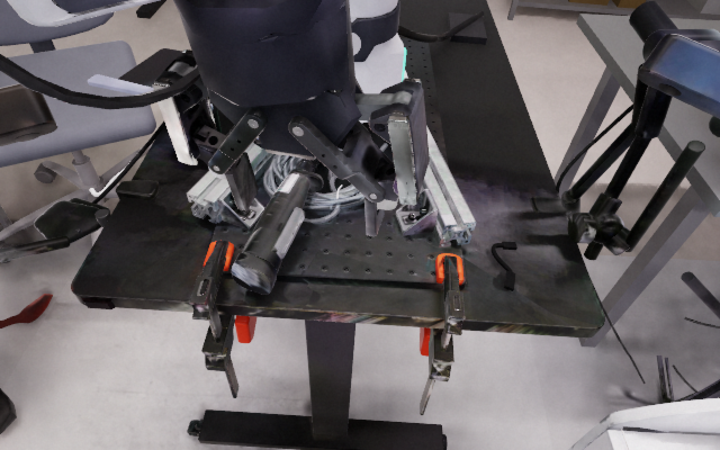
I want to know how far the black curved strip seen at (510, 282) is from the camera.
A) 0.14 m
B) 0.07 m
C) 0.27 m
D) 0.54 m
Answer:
D) 0.54 m
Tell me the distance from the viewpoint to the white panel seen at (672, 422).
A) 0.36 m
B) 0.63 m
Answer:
A) 0.36 m
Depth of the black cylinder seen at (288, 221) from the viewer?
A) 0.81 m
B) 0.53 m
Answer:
B) 0.53 m
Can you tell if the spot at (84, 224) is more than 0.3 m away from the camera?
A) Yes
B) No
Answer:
A) Yes
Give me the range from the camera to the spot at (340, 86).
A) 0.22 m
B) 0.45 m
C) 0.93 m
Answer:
A) 0.22 m
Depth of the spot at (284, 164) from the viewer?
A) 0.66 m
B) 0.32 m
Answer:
A) 0.66 m
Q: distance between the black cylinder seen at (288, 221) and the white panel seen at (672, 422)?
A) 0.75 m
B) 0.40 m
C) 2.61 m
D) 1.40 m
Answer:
B) 0.40 m
